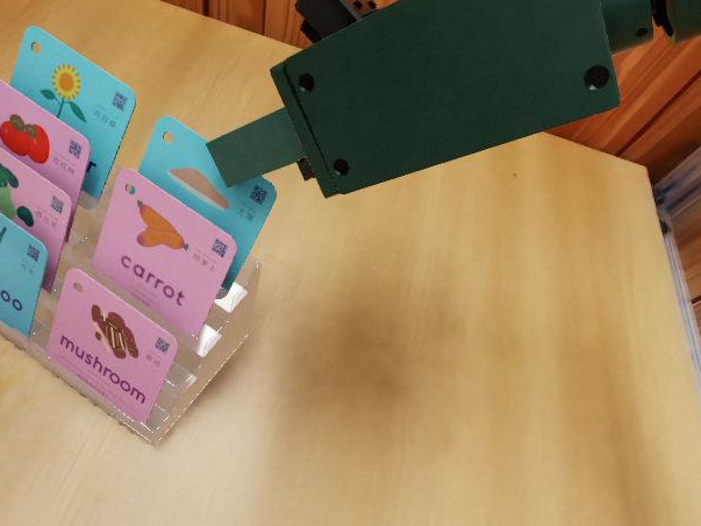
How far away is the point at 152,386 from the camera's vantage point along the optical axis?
287 millimetres

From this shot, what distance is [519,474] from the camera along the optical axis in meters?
0.355

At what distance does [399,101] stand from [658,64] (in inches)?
19.47

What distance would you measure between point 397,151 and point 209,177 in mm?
155

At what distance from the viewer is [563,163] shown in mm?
558

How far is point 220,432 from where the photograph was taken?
12.63 inches

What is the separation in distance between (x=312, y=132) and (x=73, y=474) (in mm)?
267

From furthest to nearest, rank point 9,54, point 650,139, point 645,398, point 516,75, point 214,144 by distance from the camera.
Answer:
1. point 650,139
2. point 9,54
3. point 645,398
4. point 214,144
5. point 516,75

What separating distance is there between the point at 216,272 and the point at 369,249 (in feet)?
0.608

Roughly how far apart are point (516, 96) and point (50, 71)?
27.5cm

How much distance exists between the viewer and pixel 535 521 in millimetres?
340

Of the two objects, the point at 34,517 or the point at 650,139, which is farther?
the point at 650,139

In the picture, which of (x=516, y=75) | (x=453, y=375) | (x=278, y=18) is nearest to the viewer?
(x=516, y=75)

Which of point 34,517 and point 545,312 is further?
point 545,312

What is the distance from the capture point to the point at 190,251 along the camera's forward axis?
0.879 ft

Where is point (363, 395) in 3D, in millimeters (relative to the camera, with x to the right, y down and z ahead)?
(10, 98, 357)

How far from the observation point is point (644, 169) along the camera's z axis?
23.29 inches

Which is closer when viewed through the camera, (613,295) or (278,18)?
(613,295)

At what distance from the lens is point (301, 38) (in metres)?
0.540

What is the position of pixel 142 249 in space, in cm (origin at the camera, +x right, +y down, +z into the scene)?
(-12.0, -0.8, 27.8)

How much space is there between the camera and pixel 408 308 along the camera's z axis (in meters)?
0.405

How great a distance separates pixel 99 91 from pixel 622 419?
453 mm

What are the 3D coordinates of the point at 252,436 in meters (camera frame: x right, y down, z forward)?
(-0.066, 0.117, 0.324)
